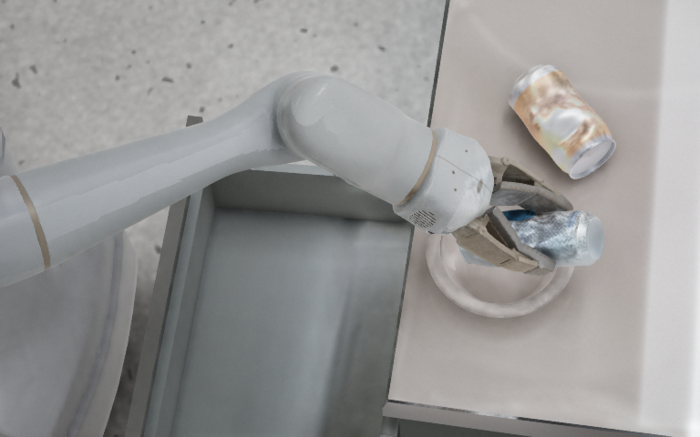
Query: Kindly provide the distance between the dented can at x=537, y=100 and point x=638, y=290. [metres] Digits only.
Result: 0.21
Query: Tell me if the dented can at x=537, y=100 is beyond 1.8 m from the camera. Return a boolean.
Result: true
Query: How far is point x=12, y=391 from me, looking through this camera, in metres? Digits only.
Result: 2.99
Query: Report the point-to-point distance between point x=558, y=151 and point x=277, y=157. [metres] Digits only.
Result: 0.32
Query: From the camera, how far is point x=558, y=151, in metres? Digits only.
Result: 2.41
Query: Please estimate how far point x=378, y=431 lies from point x=50, y=265. [metres] Digits only.
Result: 1.01
Query: Taking depth into account, what's the distance between point x=656, y=425 and point x=12, y=391, in metres? Digits only.
Result: 0.97
